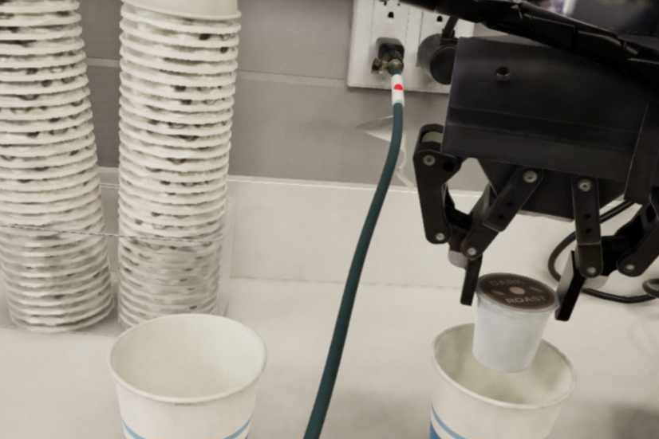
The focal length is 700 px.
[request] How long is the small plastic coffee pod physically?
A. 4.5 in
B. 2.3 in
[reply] B
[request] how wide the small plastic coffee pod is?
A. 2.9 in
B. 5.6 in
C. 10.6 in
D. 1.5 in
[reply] D
